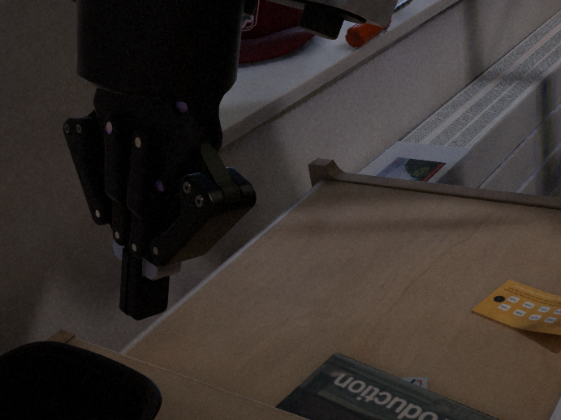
What's the distance to pixel column 337, row 21 from the camera position?
~373 millimetres
I'd like to know the distance between pixel column 330, row 321 and pixel column 94, row 350.
~188 millimetres
Give the depth of pixel column 195, row 392 relative to the camera.
~522 millimetres
Need depth of pixel column 330, row 321 from the camera.
~623 millimetres
Measured from the camera, is pixel column 35, row 246 farther than pixel column 94, row 350? (Y/N)
Y
